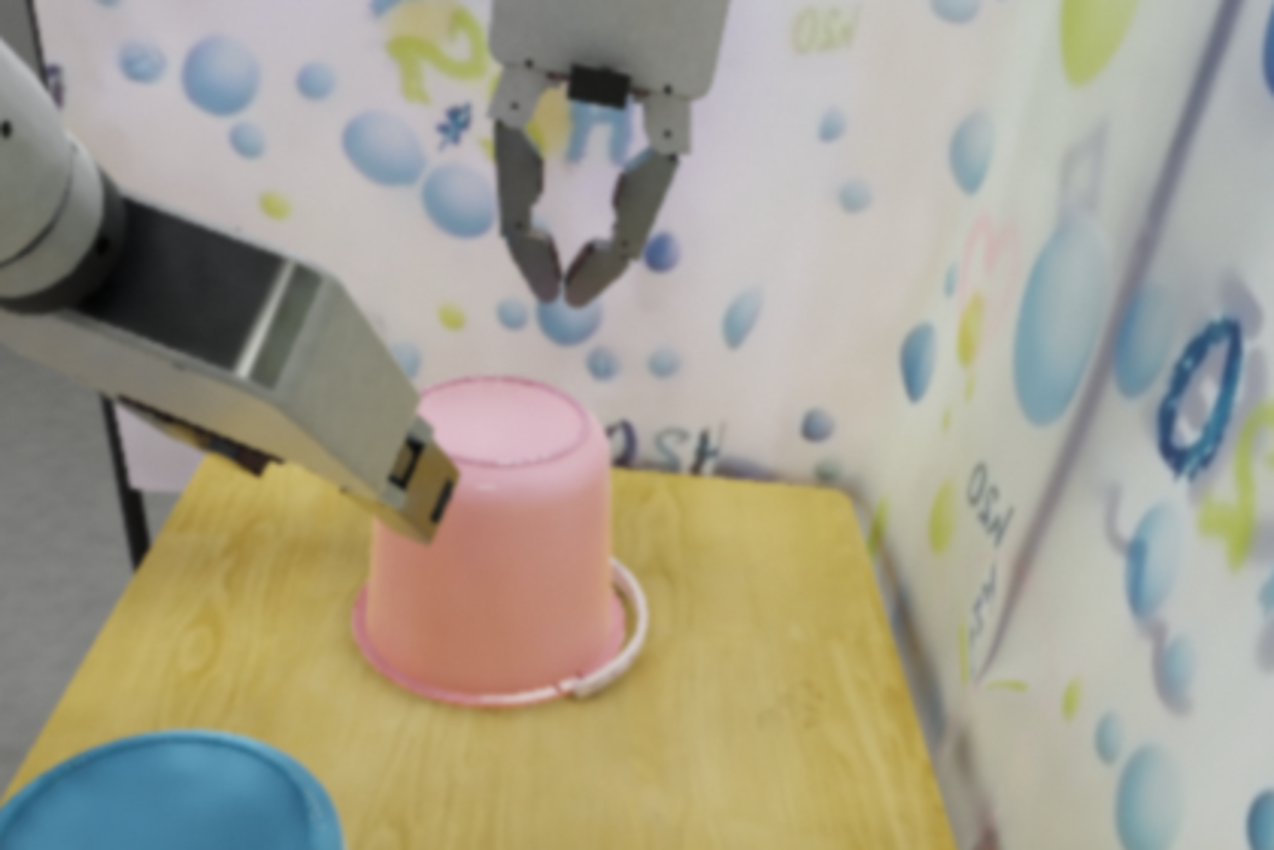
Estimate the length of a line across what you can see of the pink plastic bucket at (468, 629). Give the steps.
Actual size ≈ 23.8 cm
Opposite edges: (498, 377), (498, 706)
Size in the image = 706 − 377 = 329 px
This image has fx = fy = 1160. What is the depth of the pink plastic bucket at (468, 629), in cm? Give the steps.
Distance from the camera = focal length × actual size / size in the image = 1160 × 23.8 / 329 = 83.9 cm
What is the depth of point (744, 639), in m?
0.909
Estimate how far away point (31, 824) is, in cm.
48.8
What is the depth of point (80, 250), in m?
0.289
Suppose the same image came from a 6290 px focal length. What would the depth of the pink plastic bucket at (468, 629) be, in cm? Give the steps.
Distance from the camera = focal length × actual size / size in the image = 6290 × 23.8 / 329 = 455.0 cm
